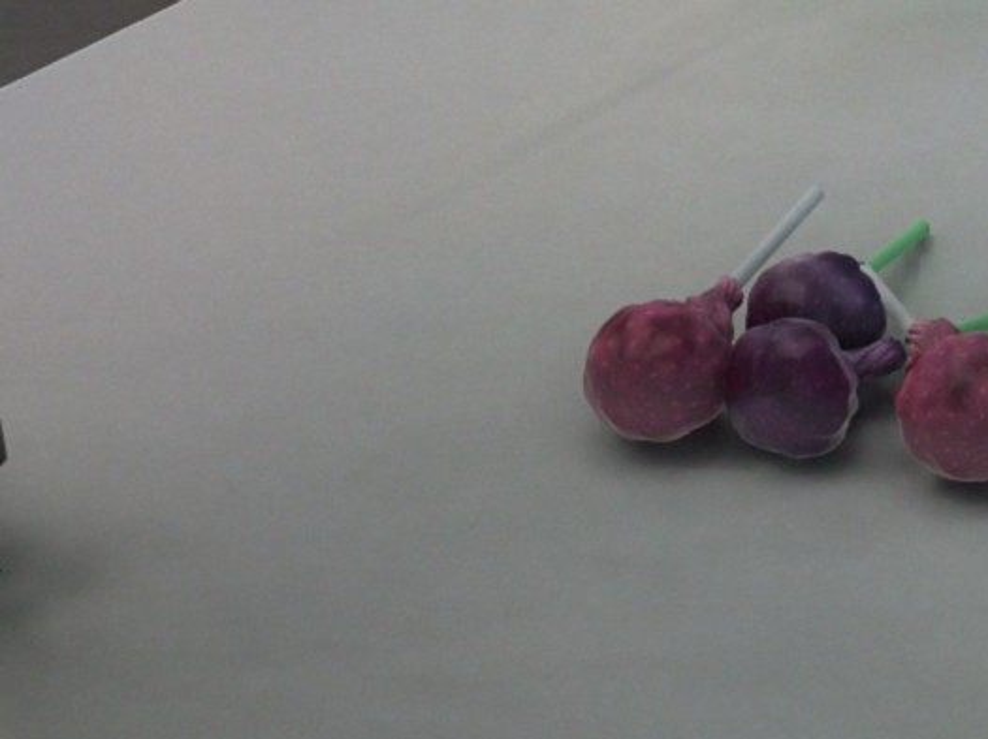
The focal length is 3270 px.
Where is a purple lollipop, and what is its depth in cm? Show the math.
Pixel: (766, 386)
Opposite edges: (796, 458), (825, 325)
Apparent span = √((825 - 796)² + (458 - 325)²) = 136 px
Real span ≈ 2.4 cm
Depth = focal length · real span / apparent span = 3270 · 2.4 / 136 = 57.7 cm
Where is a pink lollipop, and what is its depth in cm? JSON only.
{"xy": [657, 378], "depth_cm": 57.5}
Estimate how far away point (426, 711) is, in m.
0.52
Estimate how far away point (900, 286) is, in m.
0.64
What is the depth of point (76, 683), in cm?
53.5
